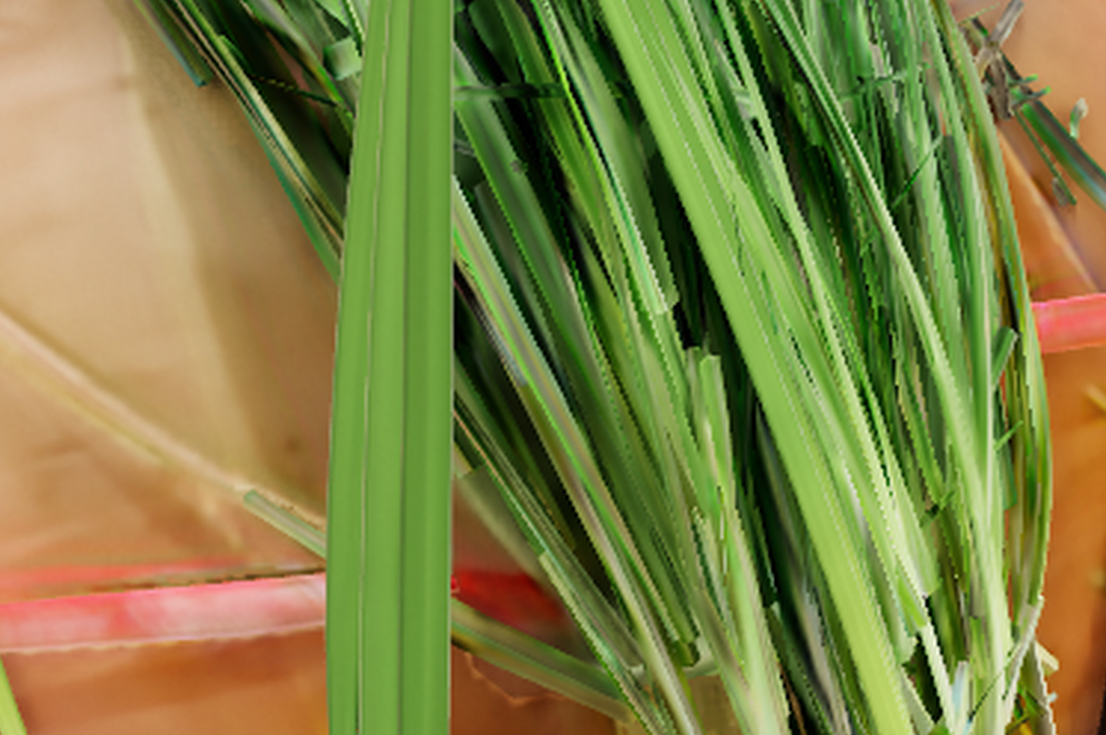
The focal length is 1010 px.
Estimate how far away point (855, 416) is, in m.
0.189
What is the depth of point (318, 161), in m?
0.242
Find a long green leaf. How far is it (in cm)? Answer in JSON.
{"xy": [407, 659], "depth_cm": 11.3}
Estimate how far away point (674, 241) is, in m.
0.218
